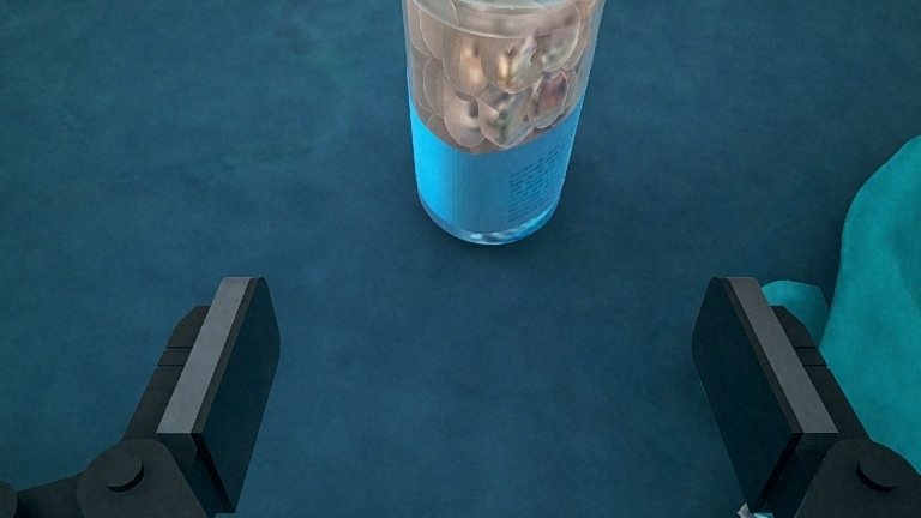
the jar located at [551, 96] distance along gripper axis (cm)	5.2
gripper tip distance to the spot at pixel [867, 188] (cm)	15.1
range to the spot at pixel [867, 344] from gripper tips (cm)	11.7
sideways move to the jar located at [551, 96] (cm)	right 1.7
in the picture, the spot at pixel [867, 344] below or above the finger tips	below
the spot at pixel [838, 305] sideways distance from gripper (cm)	right 10.2
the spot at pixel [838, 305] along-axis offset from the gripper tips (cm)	3.5
